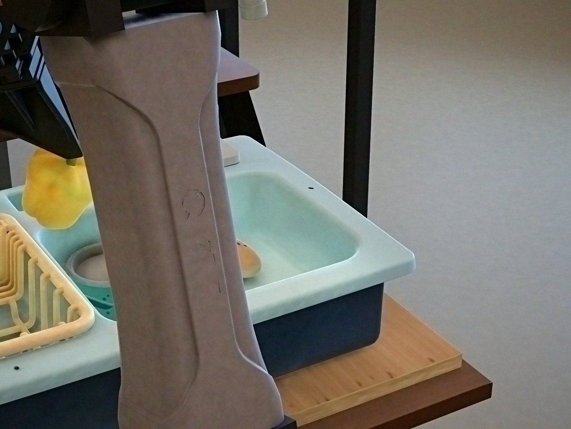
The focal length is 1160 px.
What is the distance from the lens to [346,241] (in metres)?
0.877

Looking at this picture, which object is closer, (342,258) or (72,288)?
(72,288)

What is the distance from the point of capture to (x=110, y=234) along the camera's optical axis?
51.8 cm

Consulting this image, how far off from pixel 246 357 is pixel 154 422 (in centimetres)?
5.0

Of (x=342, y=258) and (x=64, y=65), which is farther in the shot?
(x=342, y=258)

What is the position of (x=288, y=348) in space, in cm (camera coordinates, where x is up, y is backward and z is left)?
(-9.5, -82.6, -0.2)

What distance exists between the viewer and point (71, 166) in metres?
0.797

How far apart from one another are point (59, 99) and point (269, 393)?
12.15 inches

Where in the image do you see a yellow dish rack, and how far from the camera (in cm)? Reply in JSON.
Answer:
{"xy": [14, 269], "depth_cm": 84.8}

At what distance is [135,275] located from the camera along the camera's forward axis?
509 millimetres

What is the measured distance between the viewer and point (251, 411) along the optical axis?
1.744 ft

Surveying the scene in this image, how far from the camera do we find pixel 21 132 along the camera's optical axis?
776 millimetres

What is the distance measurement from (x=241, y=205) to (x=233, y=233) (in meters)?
0.454

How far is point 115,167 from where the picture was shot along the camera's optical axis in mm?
494

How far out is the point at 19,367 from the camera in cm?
71.3

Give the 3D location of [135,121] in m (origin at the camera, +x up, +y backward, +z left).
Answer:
(0.038, -0.480, 0.062)

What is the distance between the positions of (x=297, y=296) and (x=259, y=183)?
196 millimetres

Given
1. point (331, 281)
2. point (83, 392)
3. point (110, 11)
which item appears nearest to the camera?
point (110, 11)
